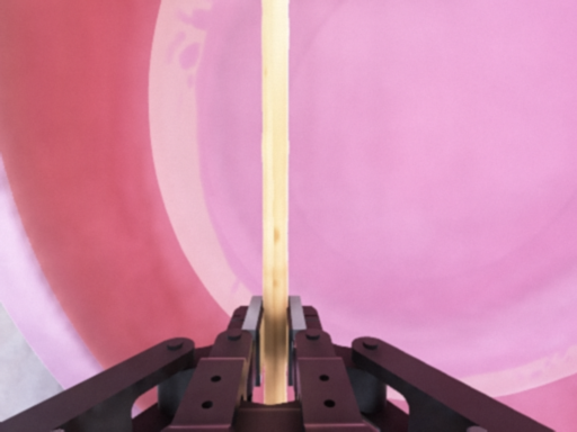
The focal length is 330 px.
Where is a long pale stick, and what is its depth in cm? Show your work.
Pixel: (274, 38)
Opposite edges: (262, 202), (288, 202)
Span in pixels = 288 − 262 = 26 px
True span ≈ 1.0 cm
Depth = focal length × true span ÷ span in pixels = 330 × 1.0 ÷ 26 = 12.7 cm
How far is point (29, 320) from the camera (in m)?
0.144
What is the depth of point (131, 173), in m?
0.184
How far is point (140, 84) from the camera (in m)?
0.181
